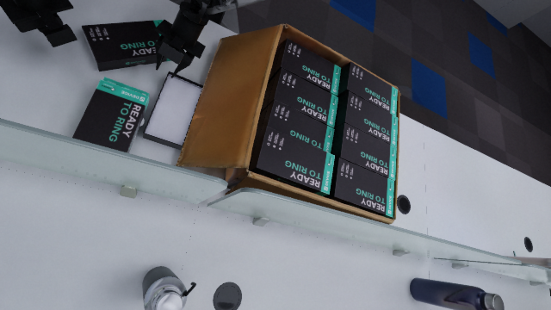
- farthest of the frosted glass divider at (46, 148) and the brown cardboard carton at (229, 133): The brown cardboard carton.
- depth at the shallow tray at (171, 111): 72 centimetres.
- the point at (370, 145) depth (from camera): 76 centimetres.
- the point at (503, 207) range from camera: 137 centimetres.
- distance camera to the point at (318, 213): 54 centimetres.
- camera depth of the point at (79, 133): 57 centimetres.
